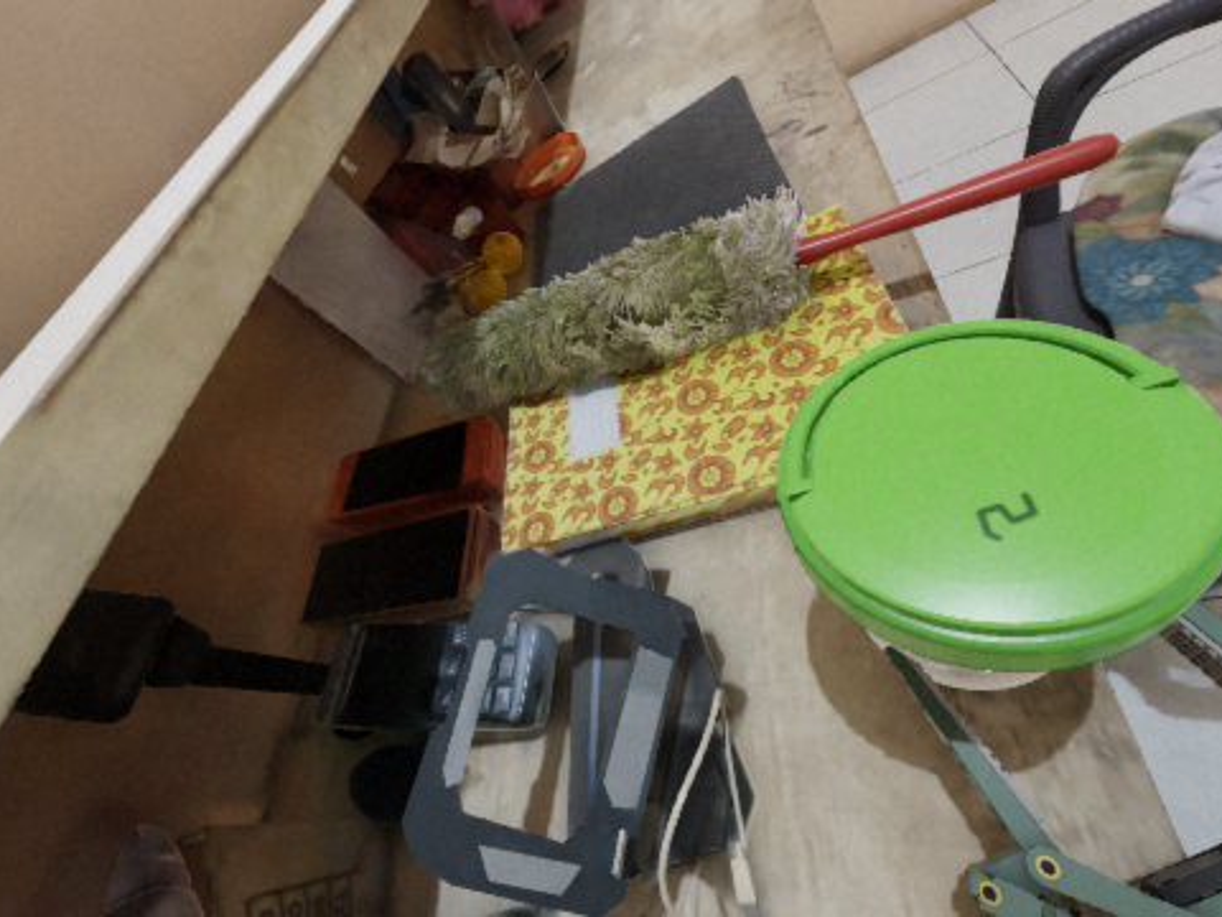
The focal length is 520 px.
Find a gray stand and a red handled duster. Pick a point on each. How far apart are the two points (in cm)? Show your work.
Gray stand: pixel (604, 587), depth ≈ 29.6 cm
Red handled duster: pixel (698, 306), depth ≈ 36.4 cm
Gap across the image ≈ 19.3 cm
Depth gap = 36.4 − 29.6 = 6.8 cm
Distance = √(gap across the image² + depth gap²) = √(19.3² + 6.8²) = 20.5 cm
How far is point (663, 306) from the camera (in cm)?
37.9
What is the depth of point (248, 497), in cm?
50.2
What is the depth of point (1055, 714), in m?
0.229
